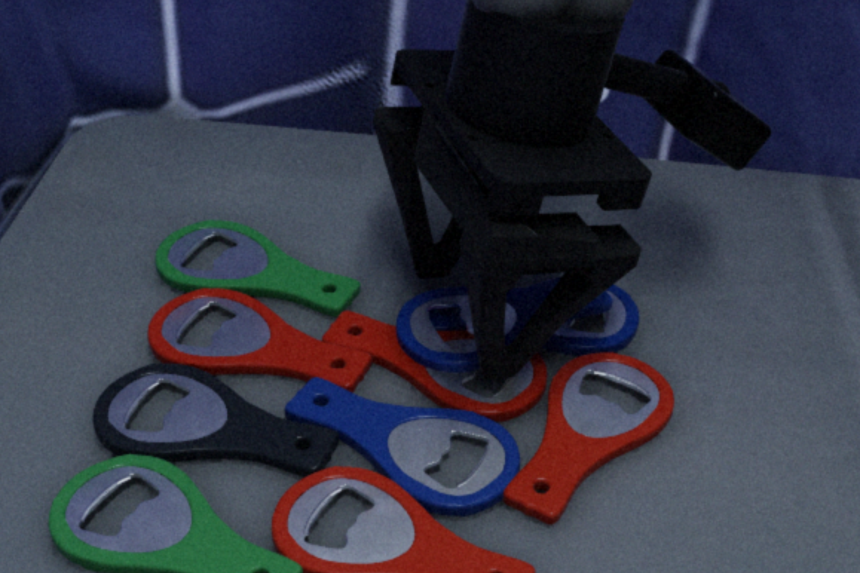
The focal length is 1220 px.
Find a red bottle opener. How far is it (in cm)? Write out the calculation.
Position in the image: (407, 530)
Edges: (274, 511), (531, 564)
Span in pixels = √((531 − 274)² + (564 − 511)²) = 262 px
Actual span ≈ 9.2 cm
Distance from the camera = focal length × actual span / span in pixels = 1220 × 9.2 / 262 = 42.8 cm
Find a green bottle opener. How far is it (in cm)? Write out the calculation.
Position in the image: (282, 272)
Edges: (157, 248), (359, 282)
Span in pixels = √((359 − 157)² + (282 − 248)²) = 205 px
Actual span ≈ 9.3 cm
Distance from the camera = focal length × actual span / span in pixels = 1220 × 9.3 / 205 = 55.3 cm
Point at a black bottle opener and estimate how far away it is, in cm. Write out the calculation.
Position in the image: (219, 435)
Edges: (96, 402), (338, 435)
Span in pixels = √((338 − 96)² + (435 − 402)²) = 244 px
Actual span ≈ 9.4 cm
Distance from the camera = focal length × actual span / span in pixels = 1220 × 9.4 / 244 = 47.0 cm
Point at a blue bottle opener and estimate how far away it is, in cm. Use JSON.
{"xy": [428, 345], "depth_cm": 49.4}
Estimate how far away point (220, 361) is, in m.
0.49
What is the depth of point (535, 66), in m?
0.42
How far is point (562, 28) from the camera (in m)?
0.41
